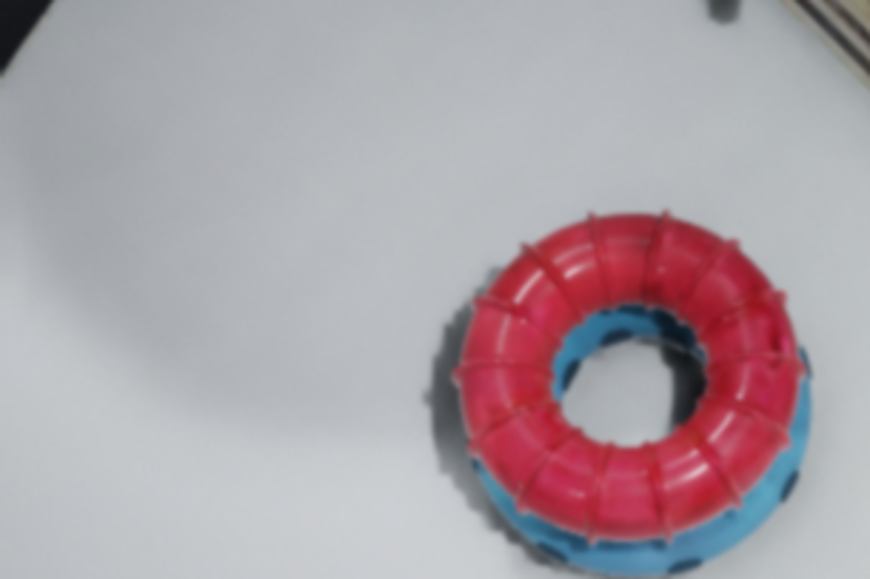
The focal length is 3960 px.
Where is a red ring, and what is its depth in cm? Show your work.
Location: (657, 506)
Opposite edges: (468, 451), (787, 305)
Size in the image = √((787 - 468)² + (451 - 305)²) = 351 px
Physical size ≈ 9.7 cm
Depth = focal length · physical size / size in the image = 3960 · 9.7 / 351 = 109.4 cm
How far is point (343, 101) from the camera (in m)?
1.180
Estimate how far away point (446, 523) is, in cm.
112.8
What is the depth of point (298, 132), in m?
1.176
